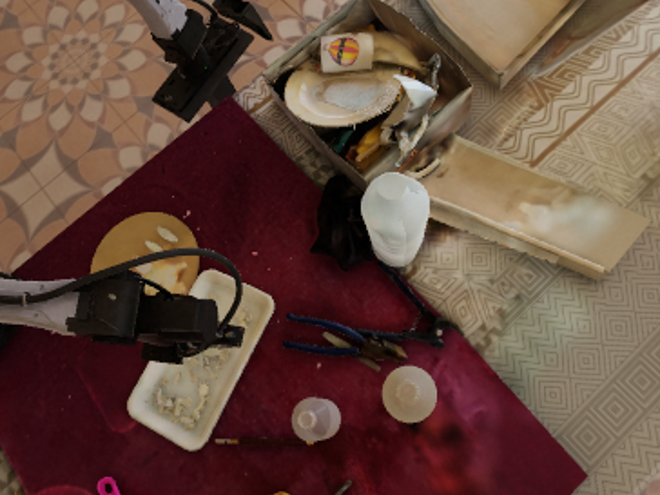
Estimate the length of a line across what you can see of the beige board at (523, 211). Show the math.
True size ≈ 34.8 cm
Edge pixels: (417, 165), (623, 255)
Apparent size = sqrt((623 - 417)^2 + (255 - 165)^2) = 225 px
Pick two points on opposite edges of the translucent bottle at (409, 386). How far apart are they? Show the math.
True size ≈ 7.1 cm
Edge pixels: (409, 366), (409, 422)
Apparent size = 422 - 366 = 56 px
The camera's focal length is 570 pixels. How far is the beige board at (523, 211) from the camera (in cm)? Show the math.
Depth = focal length * true size / apparent size = 570 * 34.8 / 225 = 88.2 cm
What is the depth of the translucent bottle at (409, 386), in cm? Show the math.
Depth = focal length * true size / apparent size = 570 * 7.1 / 56 = 72.3 cm
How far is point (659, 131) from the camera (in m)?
1.000
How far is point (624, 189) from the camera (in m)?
0.975
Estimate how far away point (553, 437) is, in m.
0.864
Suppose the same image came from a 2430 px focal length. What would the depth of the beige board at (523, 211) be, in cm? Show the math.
Depth = focal length * true size / apparent size = 2430 * 34.8 / 225 = 375.8 cm
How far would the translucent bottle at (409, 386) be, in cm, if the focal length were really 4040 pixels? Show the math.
Depth = focal length * true size / apparent size = 4040 * 7.1 / 56 = 512.2 cm
